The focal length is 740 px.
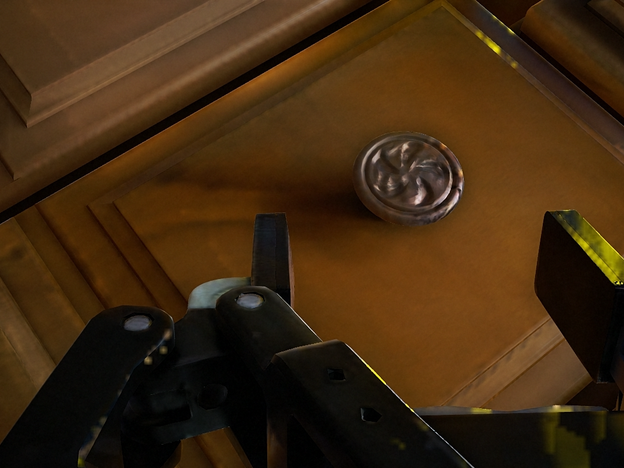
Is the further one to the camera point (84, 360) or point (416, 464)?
point (84, 360)

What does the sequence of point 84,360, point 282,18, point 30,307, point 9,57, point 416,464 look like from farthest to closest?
point 282,18 > point 9,57 > point 30,307 > point 84,360 > point 416,464

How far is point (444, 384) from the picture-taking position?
20.0 centimetres

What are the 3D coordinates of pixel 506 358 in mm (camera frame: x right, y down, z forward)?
(54, 34, 206)

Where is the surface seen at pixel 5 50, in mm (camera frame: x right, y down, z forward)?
(-104, -62, 247)

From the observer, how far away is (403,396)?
198 mm

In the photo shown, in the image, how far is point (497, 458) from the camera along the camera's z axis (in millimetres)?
93

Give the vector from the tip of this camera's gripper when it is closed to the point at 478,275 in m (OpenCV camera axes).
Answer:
(0.025, 0.010, 0.040)

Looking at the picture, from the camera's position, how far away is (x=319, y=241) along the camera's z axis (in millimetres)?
219

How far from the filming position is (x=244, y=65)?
10.56 inches

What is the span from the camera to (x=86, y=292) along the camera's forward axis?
21.9cm

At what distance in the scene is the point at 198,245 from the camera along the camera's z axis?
0.711 feet

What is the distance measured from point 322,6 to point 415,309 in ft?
0.414

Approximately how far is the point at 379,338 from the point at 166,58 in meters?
0.124

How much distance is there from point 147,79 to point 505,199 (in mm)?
126

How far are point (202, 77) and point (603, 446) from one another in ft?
0.645

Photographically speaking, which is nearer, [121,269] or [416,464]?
[416,464]

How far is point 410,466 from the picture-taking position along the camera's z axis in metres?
0.083

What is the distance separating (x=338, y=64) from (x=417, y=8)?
43mm

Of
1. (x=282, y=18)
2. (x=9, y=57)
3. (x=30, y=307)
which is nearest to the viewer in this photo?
(x=30, y=307)

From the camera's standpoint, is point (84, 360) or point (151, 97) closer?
point (84, 360)

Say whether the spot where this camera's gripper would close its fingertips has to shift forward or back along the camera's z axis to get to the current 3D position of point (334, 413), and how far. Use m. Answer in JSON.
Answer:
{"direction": "back", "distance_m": 0.084}

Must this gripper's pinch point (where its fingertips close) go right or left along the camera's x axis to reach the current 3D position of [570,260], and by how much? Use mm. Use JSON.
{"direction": "right", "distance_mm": 30}

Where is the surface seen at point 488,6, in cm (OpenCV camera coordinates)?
(12.1, -15.6, 50.9)

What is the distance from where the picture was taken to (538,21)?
0.886 feet

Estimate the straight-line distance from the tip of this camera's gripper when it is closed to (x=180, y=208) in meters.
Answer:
0.080

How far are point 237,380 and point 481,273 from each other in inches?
4.45
